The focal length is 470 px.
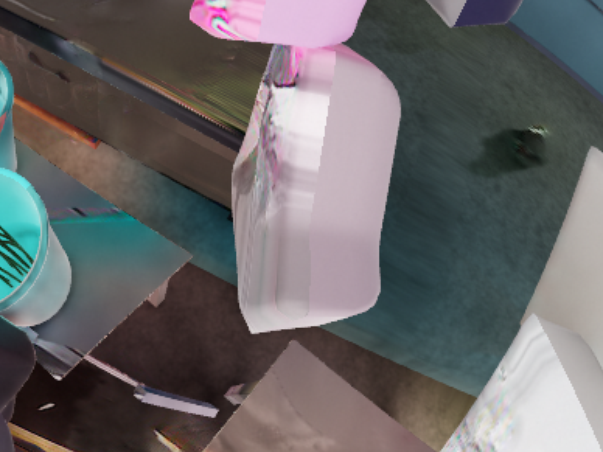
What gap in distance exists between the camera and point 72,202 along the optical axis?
766 mm

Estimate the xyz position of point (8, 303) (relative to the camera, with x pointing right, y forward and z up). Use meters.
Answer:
(-0.356, 0.484, -0.095)

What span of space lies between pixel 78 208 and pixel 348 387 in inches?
21.97

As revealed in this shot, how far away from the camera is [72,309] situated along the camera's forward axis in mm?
701

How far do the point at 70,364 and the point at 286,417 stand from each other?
400 millimetres

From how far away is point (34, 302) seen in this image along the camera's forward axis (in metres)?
0.57

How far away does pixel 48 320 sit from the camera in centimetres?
68.1

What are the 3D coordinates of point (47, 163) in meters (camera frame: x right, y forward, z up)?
(-0.472, 0.774, 0.115)

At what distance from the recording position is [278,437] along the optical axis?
478mm

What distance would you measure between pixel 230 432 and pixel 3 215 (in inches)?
19.58

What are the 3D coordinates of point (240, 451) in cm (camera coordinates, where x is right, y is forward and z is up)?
(-6.6, 45.9, -24.3)

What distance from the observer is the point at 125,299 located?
739 mm

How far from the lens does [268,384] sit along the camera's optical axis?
0.50 m

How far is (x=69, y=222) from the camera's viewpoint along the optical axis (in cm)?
75.1

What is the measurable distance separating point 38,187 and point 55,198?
41 millimetres

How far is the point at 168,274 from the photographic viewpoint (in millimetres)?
781

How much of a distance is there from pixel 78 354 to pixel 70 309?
0.08m

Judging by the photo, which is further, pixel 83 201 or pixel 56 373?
pixel 83 201

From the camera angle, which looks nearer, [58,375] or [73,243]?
[58,375]

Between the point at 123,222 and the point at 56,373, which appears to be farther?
the point at 123,222

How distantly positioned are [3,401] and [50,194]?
14.82 inches
